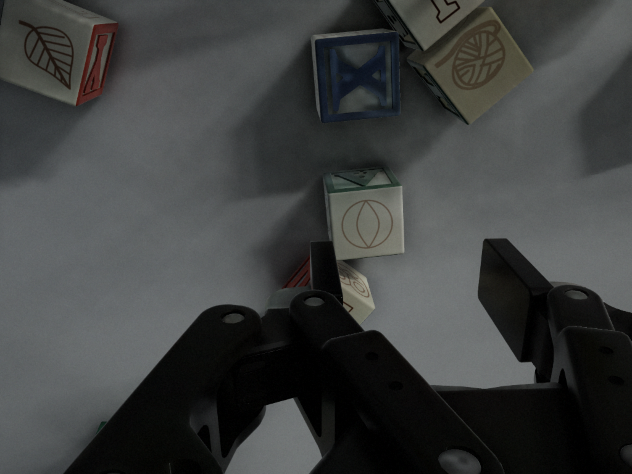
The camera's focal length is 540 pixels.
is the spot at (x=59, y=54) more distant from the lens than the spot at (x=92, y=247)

No.

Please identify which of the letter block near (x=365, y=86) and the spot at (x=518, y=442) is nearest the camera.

The spot at (x=518, y=442).

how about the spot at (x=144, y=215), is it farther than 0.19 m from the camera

Yes.

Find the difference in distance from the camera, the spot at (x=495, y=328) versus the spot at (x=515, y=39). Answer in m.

0.055 m.

